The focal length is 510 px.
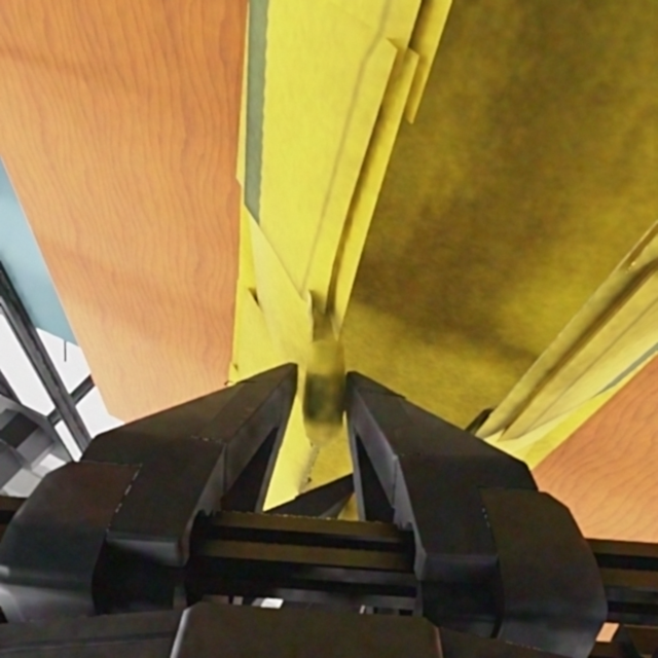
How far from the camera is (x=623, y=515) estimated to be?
0.239 meters

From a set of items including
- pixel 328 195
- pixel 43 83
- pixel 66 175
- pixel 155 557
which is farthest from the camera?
pixel 66 175

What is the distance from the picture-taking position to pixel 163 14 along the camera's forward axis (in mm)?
172

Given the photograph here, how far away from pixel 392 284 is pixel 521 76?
8.6cm

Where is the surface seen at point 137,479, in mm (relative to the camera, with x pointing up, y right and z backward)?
(-25, -31, -84)

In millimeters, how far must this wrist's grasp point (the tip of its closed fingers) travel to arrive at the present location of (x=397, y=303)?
54

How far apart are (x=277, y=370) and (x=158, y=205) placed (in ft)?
0.415

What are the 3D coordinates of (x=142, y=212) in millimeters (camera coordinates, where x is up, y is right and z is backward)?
(56, -89, -244)

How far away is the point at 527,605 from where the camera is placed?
0.072 metres

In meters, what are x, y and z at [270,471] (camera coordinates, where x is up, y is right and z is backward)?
(-0.039, -0.016, -0.139)

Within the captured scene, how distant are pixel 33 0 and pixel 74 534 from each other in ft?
0.672

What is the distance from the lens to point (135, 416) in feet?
1.367

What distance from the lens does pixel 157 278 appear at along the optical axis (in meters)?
0.274

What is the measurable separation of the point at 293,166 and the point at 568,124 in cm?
7.4

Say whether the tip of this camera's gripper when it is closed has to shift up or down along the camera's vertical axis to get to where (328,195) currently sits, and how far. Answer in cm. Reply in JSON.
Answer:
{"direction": "up", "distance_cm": 4.9}

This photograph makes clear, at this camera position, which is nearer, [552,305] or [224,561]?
[224,561]

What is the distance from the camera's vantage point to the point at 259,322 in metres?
0.234

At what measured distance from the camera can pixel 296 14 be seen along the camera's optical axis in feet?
0.395

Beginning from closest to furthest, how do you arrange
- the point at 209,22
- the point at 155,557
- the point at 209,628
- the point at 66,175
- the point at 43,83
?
the point at 209,628 → the point at 155,557 → the point at 209,22 → the point at 43,83 → the point at 66,175

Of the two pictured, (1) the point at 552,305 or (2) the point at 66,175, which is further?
(2) the point at 66,175

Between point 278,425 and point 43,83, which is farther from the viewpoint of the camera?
point 43,83

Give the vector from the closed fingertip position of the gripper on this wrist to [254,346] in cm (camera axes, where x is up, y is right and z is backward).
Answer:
(0.8, -3.6, -8.1)

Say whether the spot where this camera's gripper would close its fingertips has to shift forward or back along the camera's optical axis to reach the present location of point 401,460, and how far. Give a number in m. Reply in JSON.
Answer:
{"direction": "back", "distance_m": 0.077}

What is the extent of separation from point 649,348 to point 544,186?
0.054 m

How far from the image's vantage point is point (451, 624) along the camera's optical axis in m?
0.075

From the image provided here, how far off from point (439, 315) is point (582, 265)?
0.055 m

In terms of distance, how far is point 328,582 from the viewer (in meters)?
0.088
